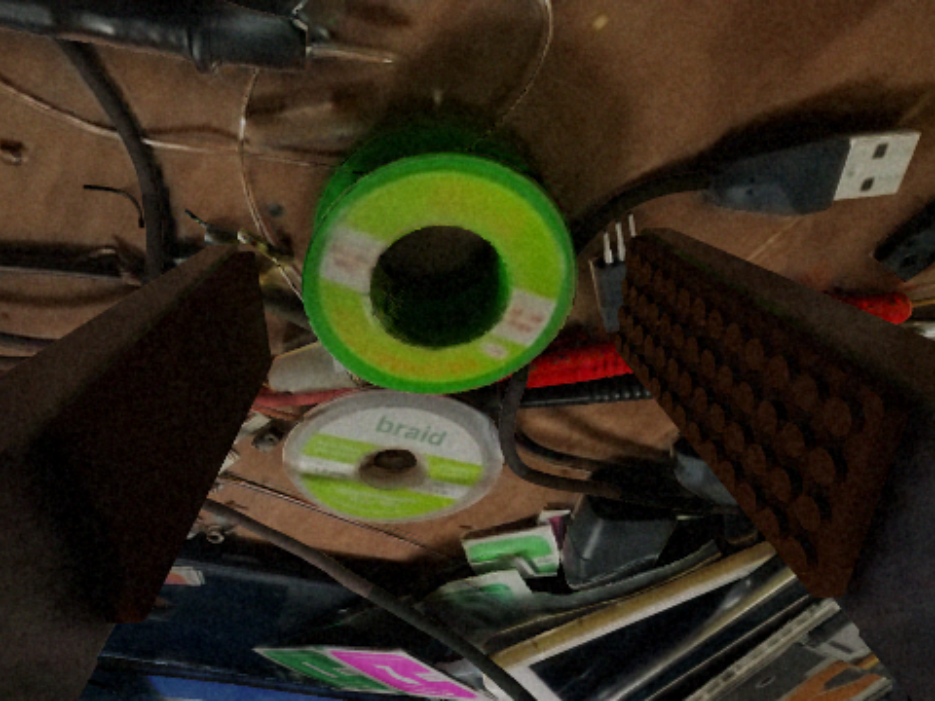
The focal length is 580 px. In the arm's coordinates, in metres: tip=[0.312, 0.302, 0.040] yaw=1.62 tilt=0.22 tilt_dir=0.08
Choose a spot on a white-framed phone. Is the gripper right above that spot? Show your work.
White-framed phone: pixel (616, 637)
Spot straight below the gripper: (432, 236)
Error right in the image ≈ 0.049 m
Error up in the image ≈ -0.112 m
Image right, in the arm's axes = (cos(yaw), sin(yaw)) = (cos(1.62), sin(1.62)) = (-0.049, 0.999)
Image up, in the arm's axes = (-sin(yaw), cos(yaw)) = (-0.999, -0.049)
Move = error right × image right + error up × image up = 0.049 × (-0.049, 0.999) + (-0.112) × (-0.999, -0.049) = (0.109, 0.054) m
Goal = tip + move = (0.312, 0.302) + (0.109, 0.054) = (0.421, 0.356) m
Length of the move = √(0.109² + 0.054²) = 0.122 m
Lined up (within 0.02 m)? 0.122 ≥ 0.02, so no
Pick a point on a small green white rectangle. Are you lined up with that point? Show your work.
Small green white rectangle: pixel (509, 550)
Spot straight below the gripper: (432, 236)
Error right in the image ≈ 0.021 m
Error up in the image ≈ -0.102 m
Image right, in the arm's axes = (cos(yaw), sin(yaw)) = (cos(1.62), sin(1.62)) = (-0.049, 0.999)
Image up, in the arm's axes = (-sin(yaw), cos(yaw)) = (-0.999, -0.049)
Move = error right × image right + error up × image up = 0.021 × (-0.049, 0.999) + (-0.102) × (-0.999, -0.049) = (0.101, 0.026) m
Goal = tip + move = (0.312, 0.302) + (0.101, 0.026) = (0.413, 0.328) m
Length of the move = √(0.101² + 0.026²) = 0.104 m
Lined up (within 0.02 m)? 0.104 ≥ 0.02, so no
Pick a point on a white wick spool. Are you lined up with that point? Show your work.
White wick spool: pixel (332, 478)
Spot straight below the gripper: (432, 236)
Error right in the image ≈ -0.027 m
Error up in the image ≈ -0.061 m
Image right, in the arm's axes = (cos(yaw), sin(yaw)) = (cos(1.62), sin(1.62)) = (-0.049, 0.999)
Image up, in the arm's axes = (-sin(yaw), cos(yaw)) = (-0.999, -0.049)
Move = error right × image right + error up × image up = -0.027 × (-0.049, 0.999) + (-0.061) × (-0.999, -0.049) = (0.062, -0.024) m
Goal = tip + move = (0.312, 0.302) + (0.062, -0.024) = (0.374, 0.278) m
Length of the move = √(0.062² + (-0.024)²) = 0.066 m
Lined up (within 0.02 m)? 0.066 ≥ 0.02, so no
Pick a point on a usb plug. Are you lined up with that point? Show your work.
Usb plug: pixel (803, 184)
Spot straight below the gripper: (432, 236)
Error right in the image ≈ 0.068 m
Error up in the image ≈ 0.011 m
Image right, in the arm's axes = (cos(yaw), sin(yaw)) = (cos(1.62), sin(1.62)) = (-0.049, 0.999)
Image up, in the arm's axes = (-sin(yaw), cos(yaw)) = (-0.999, -0.049)
Move = error right × image right + error up × image up = 0.068 × (-0.049, 0.999) + 0.011 × (-0.999, -0.049) = (-0.014, 0.067) m
Goal = tip + move = (0.312, 0.302) + (-0.014, 0.067) = (0.298, 0.369) m
Length of the move = √((-0.014)² + 0.067²) = 0.068 m
Lined up (within 0.02 m)? 0.068 ≥ 0.02, so no
